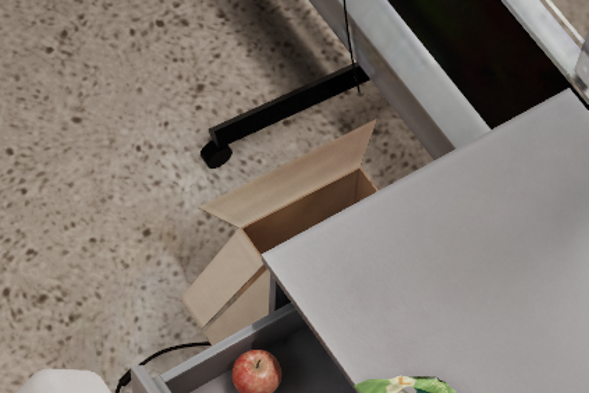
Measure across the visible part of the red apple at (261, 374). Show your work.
Actual span ≈ 7.9 cm
Endpoints: (232, 374), (281, 374)
Span in the image = 281 − 232 = 49 px
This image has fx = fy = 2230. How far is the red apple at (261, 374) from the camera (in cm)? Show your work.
Depth = focal length × actual span / span in the image = 2230 × 7.9 / 49 = 359.5 cm
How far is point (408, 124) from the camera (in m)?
4.231
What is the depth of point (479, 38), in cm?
396.2
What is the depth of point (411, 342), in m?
3.466
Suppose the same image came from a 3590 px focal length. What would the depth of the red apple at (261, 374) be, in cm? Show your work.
Depth = focal length × actual span / span in the image = 3590 × 7.9 / 49 = 578.8 cm
